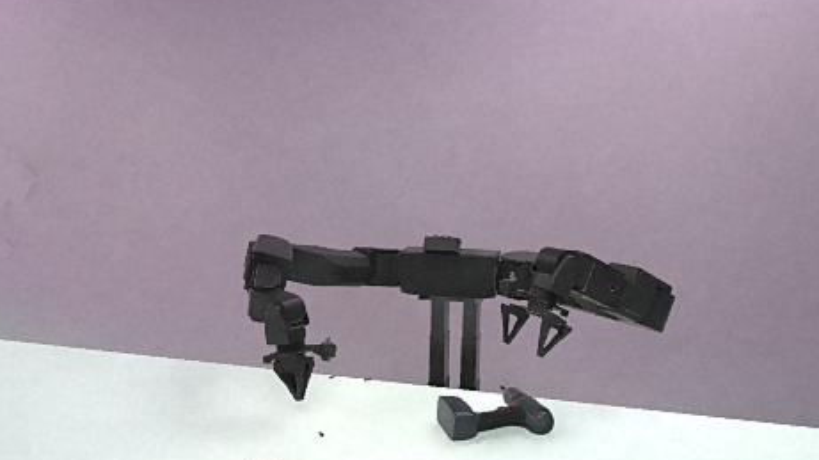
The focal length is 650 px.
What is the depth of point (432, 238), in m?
1.637
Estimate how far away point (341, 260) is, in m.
1.644
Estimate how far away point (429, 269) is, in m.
1.714
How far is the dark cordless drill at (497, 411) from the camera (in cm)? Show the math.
Physical size ≈ 21.2 cm
Endpoints: (437, 416), (546, 408)
Size in the image = √((546 − 437)² + (416 − 408)²) = 109 px
Distance from the camera = focal length × physical size ÷ size in the image = 650 × 21.2 ÷ 109 = 126.4 cm
